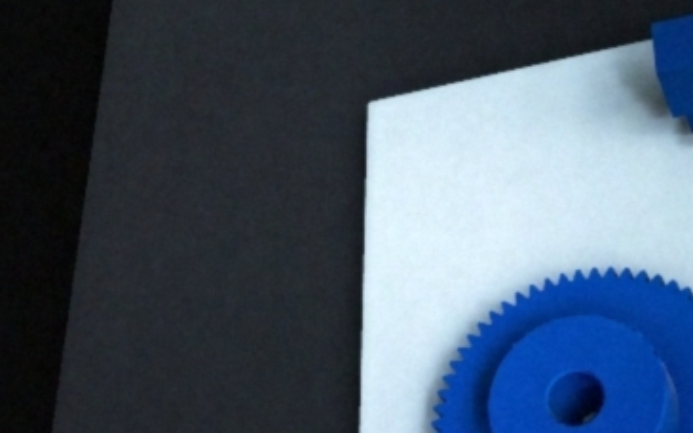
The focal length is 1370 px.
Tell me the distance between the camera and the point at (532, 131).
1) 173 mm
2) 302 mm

2

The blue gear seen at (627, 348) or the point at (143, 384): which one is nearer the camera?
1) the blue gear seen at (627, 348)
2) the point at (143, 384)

1

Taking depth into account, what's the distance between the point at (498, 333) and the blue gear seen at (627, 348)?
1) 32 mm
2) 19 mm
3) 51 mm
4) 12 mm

1

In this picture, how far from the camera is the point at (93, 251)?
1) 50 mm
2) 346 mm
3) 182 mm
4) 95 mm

2

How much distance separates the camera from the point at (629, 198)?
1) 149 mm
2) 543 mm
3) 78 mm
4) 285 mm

4

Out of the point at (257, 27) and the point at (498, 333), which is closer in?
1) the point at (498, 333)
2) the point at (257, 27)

1

